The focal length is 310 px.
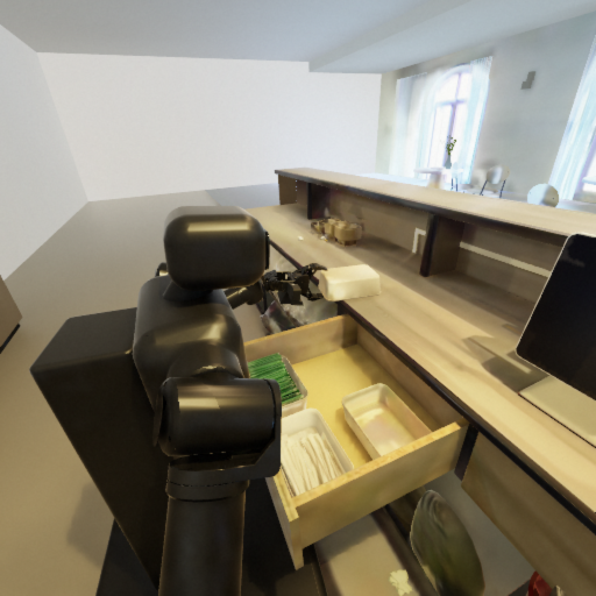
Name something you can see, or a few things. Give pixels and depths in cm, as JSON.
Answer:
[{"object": "brown container", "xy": [341, 231], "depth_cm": 164.7}, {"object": "green bag", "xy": [446, 531], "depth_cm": 86.1}]

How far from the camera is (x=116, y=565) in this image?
902 millimetres

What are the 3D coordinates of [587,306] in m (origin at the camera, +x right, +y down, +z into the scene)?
(0.537, 0.016, 0.575)

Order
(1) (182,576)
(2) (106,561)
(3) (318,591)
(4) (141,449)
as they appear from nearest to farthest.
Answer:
(1) (182,576)
(4) (141,449)
(3) (318,591)
(2) (106,561)

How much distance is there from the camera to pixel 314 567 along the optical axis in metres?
0.878

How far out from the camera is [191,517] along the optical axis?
315 mm

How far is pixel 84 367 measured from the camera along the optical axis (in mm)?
465

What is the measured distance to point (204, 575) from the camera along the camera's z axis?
0.993 ft

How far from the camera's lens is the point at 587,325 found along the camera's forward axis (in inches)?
22.71

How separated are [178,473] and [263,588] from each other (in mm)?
792

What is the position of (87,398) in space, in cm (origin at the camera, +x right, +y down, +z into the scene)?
(-33.2, 15.9, 49.0)

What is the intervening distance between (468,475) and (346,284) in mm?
656

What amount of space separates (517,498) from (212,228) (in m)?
0.762

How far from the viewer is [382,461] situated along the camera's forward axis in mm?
638

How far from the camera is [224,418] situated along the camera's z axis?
1.133 ft

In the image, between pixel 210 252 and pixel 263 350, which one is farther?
pixel 263 350

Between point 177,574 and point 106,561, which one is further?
point 106,561

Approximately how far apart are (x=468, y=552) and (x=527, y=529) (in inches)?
12.46
